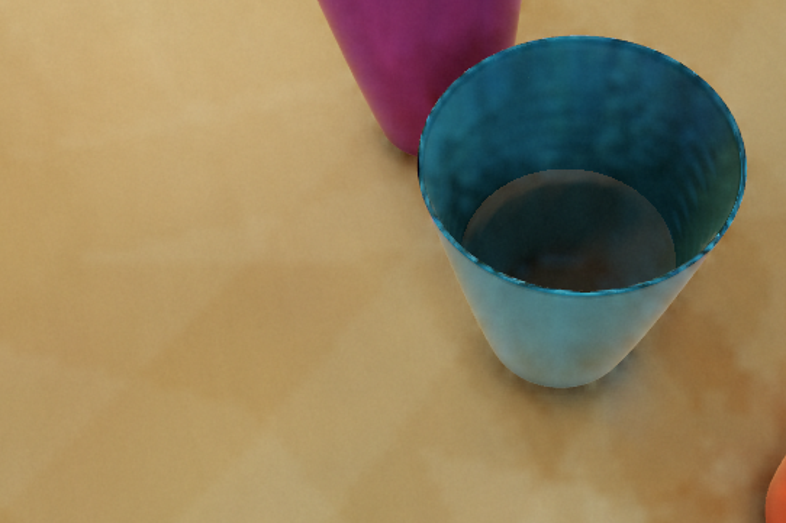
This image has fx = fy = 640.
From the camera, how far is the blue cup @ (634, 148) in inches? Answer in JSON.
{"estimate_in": 7.4}
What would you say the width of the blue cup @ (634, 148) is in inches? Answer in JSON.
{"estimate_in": 3.0}
